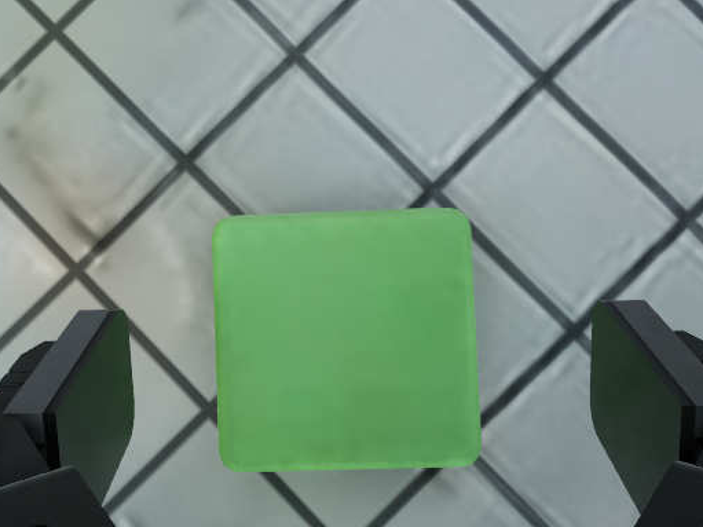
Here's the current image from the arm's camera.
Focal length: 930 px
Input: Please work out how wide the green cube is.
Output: around 4.9 cm
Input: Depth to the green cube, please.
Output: around 17.4 cm
